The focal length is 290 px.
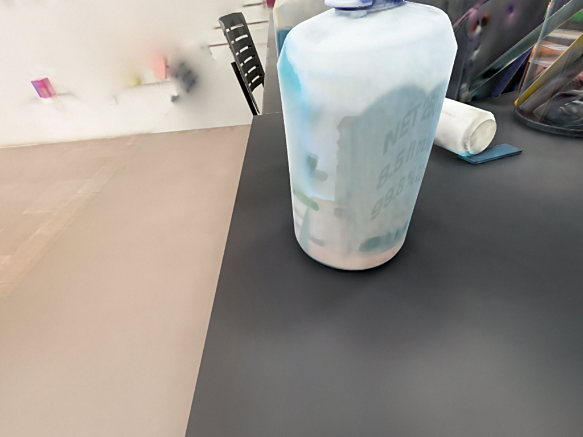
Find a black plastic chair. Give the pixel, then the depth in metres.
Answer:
(244, 89), 0.912 metres

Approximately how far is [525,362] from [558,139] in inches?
8.07

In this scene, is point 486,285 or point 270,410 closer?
point 270,410

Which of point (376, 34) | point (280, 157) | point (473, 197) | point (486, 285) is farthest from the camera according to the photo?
point (280, 157)

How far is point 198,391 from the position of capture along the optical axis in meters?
0.108

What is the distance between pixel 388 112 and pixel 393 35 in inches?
0.79

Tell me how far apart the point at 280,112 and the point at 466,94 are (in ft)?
0.625

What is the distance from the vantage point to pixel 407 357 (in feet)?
0.362

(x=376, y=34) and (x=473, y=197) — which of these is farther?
(x=473, y=197)

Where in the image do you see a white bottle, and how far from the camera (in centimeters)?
(347, 105), 8.9 centimeters

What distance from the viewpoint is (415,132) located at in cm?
9.7

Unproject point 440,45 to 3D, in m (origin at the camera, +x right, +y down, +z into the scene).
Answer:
(0.043, -0.050, 0.084)

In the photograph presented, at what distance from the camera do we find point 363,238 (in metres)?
0.126

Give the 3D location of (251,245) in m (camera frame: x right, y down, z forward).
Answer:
(-0.023, 0.015, 0.165)

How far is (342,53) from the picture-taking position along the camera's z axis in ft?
0.271

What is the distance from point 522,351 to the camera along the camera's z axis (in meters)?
0.108

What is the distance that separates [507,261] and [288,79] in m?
0.131

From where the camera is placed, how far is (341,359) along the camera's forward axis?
0.112m

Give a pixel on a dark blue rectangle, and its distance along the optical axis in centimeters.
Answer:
(509, 149), 21.5 centimeters

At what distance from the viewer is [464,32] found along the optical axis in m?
0.255
